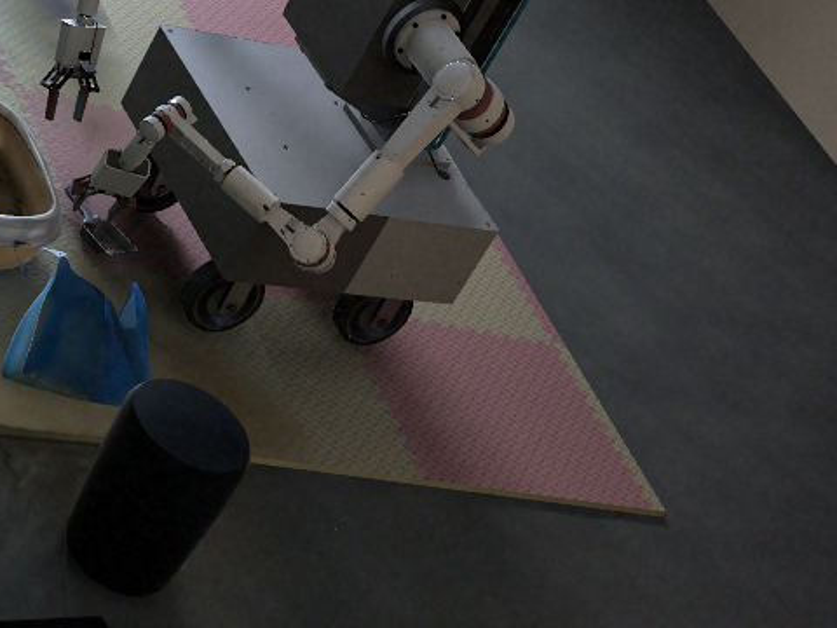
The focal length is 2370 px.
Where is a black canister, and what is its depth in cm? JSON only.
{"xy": [180, 443], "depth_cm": 377.3}
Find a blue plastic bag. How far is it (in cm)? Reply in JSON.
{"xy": [74, 332], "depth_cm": 421.5}
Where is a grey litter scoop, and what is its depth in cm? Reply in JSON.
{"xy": [98, 227], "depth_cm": 470.0}
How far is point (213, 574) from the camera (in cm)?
406.8
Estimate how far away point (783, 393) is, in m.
5.599
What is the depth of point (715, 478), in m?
5.130
